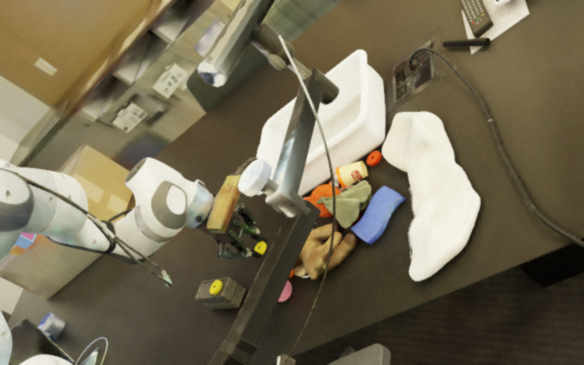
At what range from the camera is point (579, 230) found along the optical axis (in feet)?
2.847

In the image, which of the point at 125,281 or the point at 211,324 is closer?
the point at 211,324

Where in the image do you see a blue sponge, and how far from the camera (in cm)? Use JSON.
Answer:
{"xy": [385, 204], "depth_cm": 120.4}

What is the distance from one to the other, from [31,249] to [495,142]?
193.8 cm

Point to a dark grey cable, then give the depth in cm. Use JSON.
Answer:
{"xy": [532, 209], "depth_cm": 91.5}

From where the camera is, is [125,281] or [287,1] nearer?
[125,281]

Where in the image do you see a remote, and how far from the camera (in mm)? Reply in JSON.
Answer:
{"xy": [480, 19], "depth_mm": 1300}

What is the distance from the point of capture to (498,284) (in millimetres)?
1858

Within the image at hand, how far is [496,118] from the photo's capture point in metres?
1.126

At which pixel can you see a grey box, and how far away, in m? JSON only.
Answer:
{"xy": [207, 296], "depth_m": 1.457}

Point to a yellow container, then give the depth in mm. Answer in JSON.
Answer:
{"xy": [351, 170], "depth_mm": 1323}

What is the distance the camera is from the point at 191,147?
2.327 metres

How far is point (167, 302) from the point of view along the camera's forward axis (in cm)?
174.6

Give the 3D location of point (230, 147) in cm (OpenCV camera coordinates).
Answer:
(-19.9, -11.5, 203.0)

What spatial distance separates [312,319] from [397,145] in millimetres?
383

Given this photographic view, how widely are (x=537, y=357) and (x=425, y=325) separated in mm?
413

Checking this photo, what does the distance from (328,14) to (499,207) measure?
3.938 feet

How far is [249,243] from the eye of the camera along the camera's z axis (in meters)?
1.574

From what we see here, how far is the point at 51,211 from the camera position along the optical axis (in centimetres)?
101.6

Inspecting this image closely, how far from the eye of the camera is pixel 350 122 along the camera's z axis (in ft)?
4.977

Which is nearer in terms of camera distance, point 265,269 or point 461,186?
point 265,269

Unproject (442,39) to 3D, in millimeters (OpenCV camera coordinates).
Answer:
(341, -326, 1415)

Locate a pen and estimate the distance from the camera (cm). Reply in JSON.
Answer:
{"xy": [470, 43], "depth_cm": 129.2}
